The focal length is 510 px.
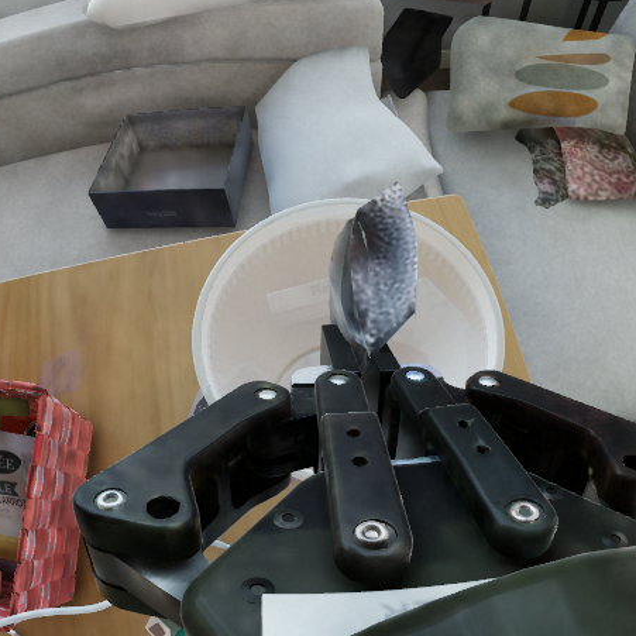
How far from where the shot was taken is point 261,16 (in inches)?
39.12

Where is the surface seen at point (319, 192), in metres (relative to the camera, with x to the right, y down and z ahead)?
(0.004, -0.231, 0.927)

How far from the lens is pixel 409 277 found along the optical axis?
16.1 cm

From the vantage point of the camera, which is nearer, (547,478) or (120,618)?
(547,478)

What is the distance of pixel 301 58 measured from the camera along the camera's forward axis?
3.484 ft

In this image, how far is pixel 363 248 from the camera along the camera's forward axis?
170 millimetres

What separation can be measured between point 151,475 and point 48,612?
0.173m

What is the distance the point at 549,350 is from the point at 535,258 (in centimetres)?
18.4

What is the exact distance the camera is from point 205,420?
0.350ft

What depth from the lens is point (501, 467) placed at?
0.086 meters

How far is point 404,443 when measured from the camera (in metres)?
0.119

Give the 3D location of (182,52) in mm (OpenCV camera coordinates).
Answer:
(-321, -641, 1093)

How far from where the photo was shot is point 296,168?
95.8 cm

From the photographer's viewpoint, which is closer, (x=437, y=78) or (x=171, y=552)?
(x=171, y=552)

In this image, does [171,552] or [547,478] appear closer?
[171,552]

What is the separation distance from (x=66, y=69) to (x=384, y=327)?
129.5 cm

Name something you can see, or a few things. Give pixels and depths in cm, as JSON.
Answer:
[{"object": "cushion", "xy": [584, 85], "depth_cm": 94.9}, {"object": "shoe box", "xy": [162, 175], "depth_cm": 113.6}]

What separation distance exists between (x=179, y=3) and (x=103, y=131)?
0.434m
